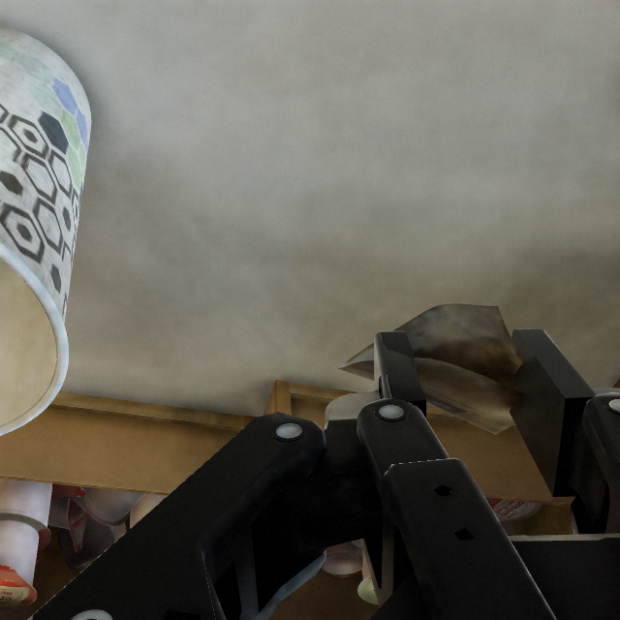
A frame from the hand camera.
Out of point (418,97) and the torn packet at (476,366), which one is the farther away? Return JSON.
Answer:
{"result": "point (418,97)"}
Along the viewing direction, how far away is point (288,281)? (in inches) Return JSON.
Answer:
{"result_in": 12.2}
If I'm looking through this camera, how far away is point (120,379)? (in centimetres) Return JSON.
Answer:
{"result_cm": 34.8}
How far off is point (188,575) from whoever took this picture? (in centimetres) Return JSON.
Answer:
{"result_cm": 8.6}
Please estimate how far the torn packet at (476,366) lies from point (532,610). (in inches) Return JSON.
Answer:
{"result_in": 4.1}
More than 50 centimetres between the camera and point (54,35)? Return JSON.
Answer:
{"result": false}
